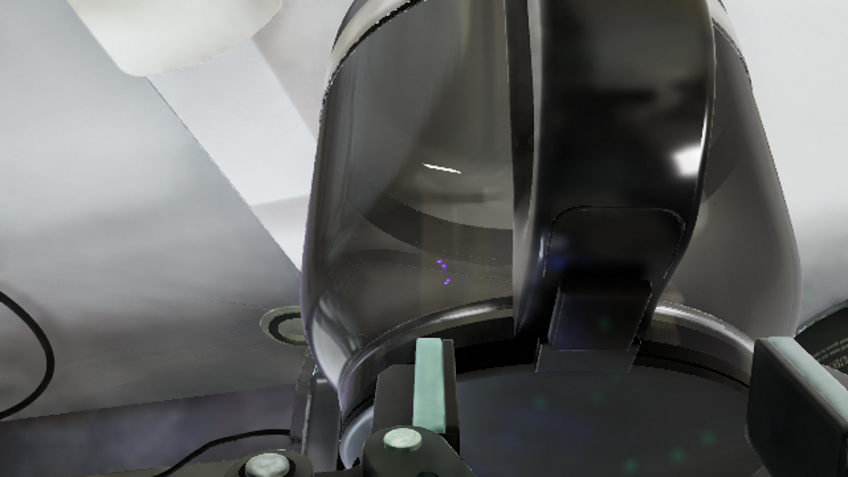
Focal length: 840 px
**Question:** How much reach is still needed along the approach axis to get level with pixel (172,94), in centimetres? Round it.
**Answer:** approx. 19 centimetres

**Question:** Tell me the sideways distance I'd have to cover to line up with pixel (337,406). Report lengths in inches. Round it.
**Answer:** left 3 inches

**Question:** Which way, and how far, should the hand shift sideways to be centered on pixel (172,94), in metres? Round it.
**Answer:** left 0.14 metres

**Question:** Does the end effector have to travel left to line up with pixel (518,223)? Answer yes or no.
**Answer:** yes

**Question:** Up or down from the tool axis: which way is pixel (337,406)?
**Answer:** down

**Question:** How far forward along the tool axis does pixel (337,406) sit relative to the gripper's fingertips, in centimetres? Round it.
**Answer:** approx. 24 centimetres

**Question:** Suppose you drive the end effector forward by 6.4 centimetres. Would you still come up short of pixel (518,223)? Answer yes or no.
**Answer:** no

